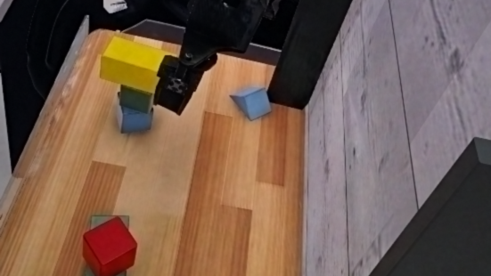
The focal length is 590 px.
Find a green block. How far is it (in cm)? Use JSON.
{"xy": [127, 94], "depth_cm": 53.1}
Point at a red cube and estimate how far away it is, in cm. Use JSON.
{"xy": [104, 239], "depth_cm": 42.2}
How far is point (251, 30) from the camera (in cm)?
40.4
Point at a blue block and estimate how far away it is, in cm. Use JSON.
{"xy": [255, 96], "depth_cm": 61.3}
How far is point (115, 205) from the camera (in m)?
0.507
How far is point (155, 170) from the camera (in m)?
0.541
